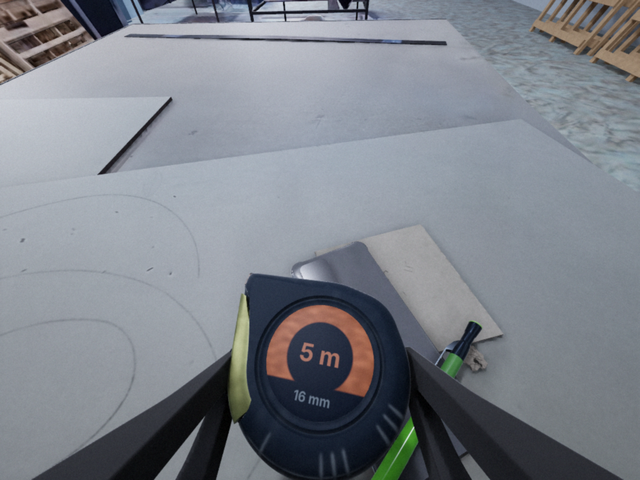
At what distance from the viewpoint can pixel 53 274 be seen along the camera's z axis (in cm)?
23.4

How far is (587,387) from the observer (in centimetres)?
16.5

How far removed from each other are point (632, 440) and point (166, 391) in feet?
0.994

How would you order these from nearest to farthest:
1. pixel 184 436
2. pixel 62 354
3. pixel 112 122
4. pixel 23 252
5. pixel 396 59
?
pixel 184 436 < pixel 62 354 < pixel 23 252 < pixel 112 122 < pixel 396 59

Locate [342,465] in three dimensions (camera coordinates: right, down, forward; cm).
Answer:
(0.6, 6.4, 6.8)

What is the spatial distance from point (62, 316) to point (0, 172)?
327 millimetres

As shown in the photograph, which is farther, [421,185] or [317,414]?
[421,185]

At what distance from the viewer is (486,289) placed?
21.3 centimetres

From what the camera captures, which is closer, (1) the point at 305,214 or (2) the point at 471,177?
(1) the point at 305,214

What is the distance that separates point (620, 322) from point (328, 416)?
0.872 feet

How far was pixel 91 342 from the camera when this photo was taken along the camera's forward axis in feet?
0.634

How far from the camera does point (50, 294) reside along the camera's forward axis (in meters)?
0.221

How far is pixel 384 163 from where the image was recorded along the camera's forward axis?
0.334m

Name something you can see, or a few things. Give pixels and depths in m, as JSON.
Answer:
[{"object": "light grey board", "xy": [33, 157], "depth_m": 0.373}, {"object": "long dark metal straightedge", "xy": [231, 37], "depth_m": 0.781}]

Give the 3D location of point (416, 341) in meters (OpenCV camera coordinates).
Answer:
(0.070, 0.074, 0.175)

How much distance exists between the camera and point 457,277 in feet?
0.709

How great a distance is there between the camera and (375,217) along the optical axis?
27.0 centimetres

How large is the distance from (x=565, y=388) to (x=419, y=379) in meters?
0.169
